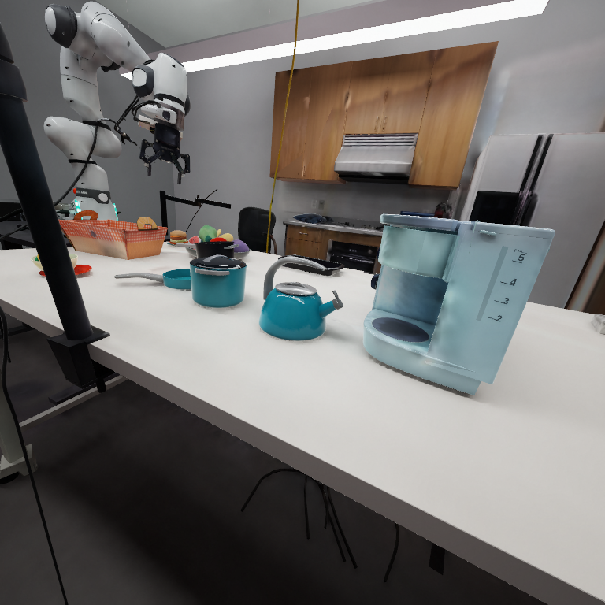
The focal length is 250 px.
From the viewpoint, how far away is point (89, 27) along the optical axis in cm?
82.1

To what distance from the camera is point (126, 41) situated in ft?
2.728

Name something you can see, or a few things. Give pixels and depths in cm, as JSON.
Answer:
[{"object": "teal toy pot", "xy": [206, 292], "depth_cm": 49.4}, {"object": "teal toy frying pan", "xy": [176, 280], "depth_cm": 58.4}, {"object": "teal toy kettle", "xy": [280, 313], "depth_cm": 41.0}, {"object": "orange checkered box", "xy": [139, 238], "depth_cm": 82.0}, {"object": "kettle lid", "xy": [288, 288], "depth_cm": 42.4}]

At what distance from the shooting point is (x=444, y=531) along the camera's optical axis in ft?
0.608

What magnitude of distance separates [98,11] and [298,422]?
4.413ft

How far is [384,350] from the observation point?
0.363 m

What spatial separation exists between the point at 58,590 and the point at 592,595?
108.2cm

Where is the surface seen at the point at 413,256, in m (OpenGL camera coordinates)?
(0.137, 0.057, -0.312)

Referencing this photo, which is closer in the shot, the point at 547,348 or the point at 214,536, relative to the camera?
the point at 547,348

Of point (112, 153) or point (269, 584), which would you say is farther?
point (112, 153)

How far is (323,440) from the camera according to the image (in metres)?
0.238

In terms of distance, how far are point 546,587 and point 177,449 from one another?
1.180m

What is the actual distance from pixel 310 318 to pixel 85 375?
332 millimetres

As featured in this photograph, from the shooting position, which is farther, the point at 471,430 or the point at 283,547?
the point at 283,547

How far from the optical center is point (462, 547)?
0.182m

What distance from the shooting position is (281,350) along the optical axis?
1.267 ft

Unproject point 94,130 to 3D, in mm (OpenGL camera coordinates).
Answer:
(-850, 705, -1041)

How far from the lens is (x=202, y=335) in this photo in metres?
0.401
